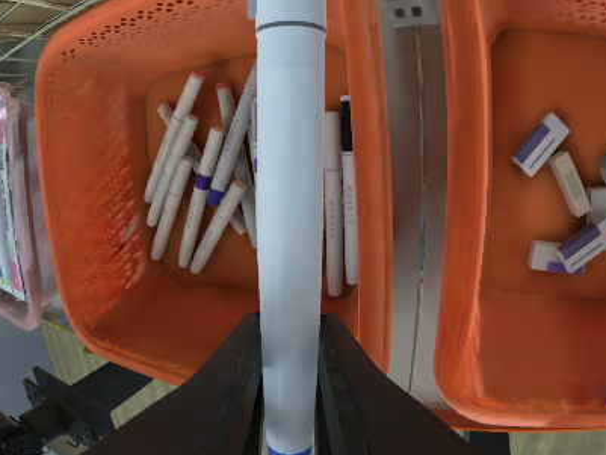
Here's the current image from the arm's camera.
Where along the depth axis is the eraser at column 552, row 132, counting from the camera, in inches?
7.4
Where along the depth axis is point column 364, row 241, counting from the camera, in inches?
6.2
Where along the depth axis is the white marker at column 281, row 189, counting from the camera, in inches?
2.7
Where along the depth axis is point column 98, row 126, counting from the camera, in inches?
10.5
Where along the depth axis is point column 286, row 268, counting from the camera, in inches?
2.8
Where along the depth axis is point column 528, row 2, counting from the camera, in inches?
6.3
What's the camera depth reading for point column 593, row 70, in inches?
6.9
